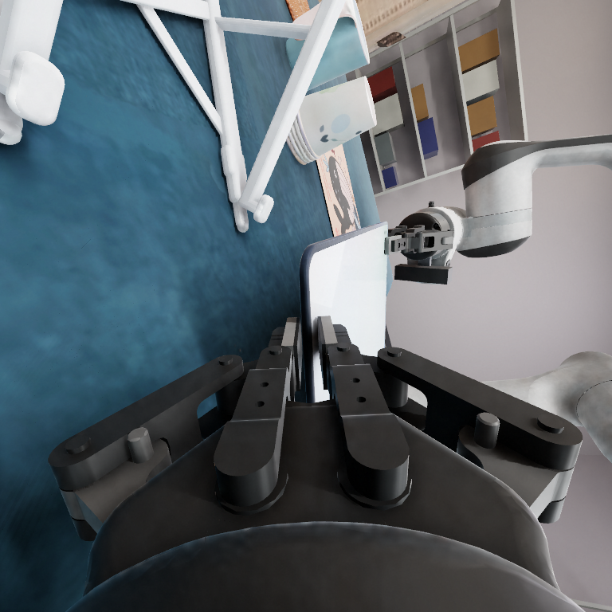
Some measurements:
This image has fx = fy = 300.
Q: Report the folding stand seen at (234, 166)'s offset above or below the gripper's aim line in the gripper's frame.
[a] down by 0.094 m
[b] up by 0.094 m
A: b
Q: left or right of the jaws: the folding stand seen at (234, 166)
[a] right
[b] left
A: b
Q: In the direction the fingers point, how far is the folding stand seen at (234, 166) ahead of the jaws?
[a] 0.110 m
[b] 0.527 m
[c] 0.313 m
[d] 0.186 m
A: a
